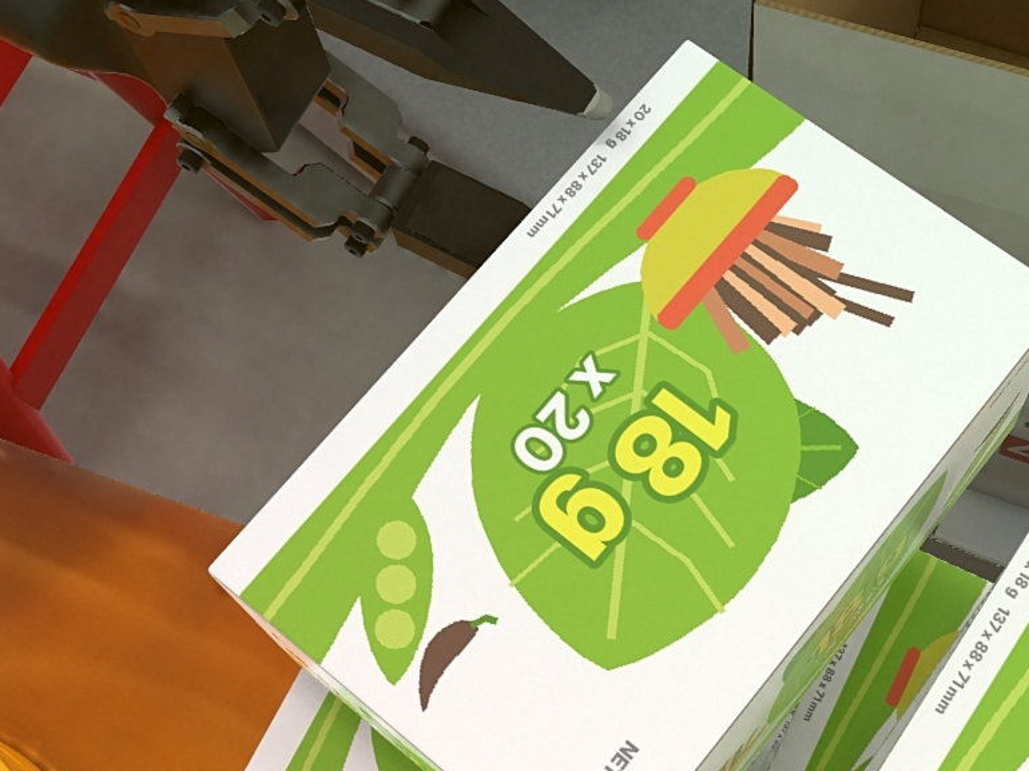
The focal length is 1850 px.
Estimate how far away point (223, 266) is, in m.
1.583
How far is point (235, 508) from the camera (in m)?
1.501
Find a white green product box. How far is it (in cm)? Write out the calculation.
Location: (516, 535)
Opposite edges: (407, 756), (897, 180)
Apparent span = sqrt((897 - 407)^2 + (756 - 180)^2) = 756 px
Physical span ≈ 14.0 cm
Depth = focal length * physical span / apparent span = 1850 * 14.0 / 756 = 34.3 cm
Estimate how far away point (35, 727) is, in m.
0.766
